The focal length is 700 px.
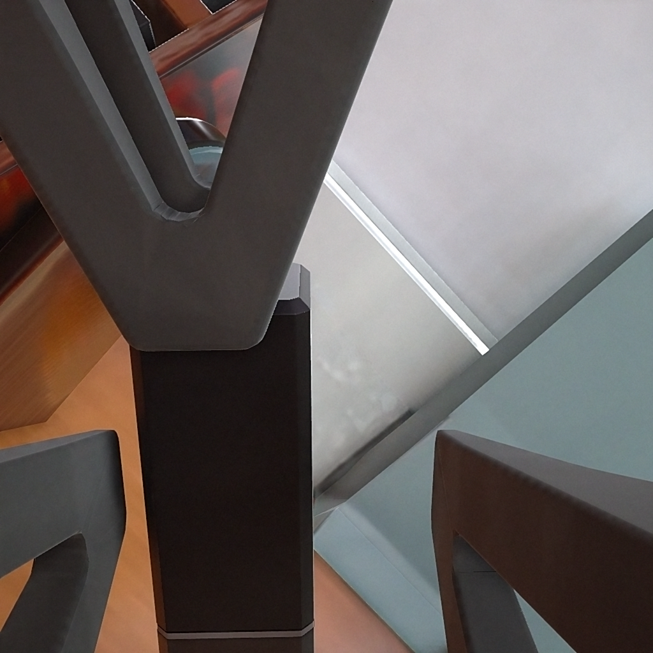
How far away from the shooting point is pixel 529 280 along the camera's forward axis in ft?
1.426

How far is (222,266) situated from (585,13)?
1.353ft

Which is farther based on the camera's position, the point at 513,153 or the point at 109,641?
the point at 513,153

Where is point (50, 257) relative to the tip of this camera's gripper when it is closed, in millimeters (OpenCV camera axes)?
(-67, -38, 96)

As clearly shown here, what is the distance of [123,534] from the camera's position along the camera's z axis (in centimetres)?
9.1

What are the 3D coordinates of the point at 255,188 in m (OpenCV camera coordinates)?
(-0.007, -0.013, 0.067)

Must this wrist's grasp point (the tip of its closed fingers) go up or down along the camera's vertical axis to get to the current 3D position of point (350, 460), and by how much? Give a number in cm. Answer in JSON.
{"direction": "down", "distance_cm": 6.5}

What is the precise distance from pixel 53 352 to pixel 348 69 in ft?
0.660

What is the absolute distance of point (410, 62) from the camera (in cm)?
41.7

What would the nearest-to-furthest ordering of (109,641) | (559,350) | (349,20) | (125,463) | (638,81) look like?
1. (349,20)
2. (109,641)
3. (125,463)
4. (559,350)
5. (638,81)

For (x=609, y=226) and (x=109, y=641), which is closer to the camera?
(x=109, y=641)

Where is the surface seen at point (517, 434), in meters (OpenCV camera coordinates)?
(0.102, 0.057, 0.372)

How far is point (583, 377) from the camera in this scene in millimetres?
363

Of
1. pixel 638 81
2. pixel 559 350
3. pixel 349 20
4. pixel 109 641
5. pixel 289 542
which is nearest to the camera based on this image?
pixel 349 20

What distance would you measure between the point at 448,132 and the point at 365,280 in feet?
0.338

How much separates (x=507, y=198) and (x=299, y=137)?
1.262 ft

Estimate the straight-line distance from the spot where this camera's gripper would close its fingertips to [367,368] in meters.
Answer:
0.338

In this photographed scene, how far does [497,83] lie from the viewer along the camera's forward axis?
1.366 feet

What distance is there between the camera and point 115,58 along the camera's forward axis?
87 mm

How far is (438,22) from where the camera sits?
413 mm

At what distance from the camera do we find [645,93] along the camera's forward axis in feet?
1.352

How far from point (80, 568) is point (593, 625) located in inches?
2.23

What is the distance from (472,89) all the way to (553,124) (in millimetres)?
52

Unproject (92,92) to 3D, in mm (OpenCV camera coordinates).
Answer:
(-21, -21, 64)

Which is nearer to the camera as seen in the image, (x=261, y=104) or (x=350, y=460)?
(x=261, y=104)

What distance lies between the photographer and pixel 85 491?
0.077 meters

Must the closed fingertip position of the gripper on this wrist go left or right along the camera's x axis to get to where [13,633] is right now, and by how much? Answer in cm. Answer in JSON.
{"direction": "left", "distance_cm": 2.6}
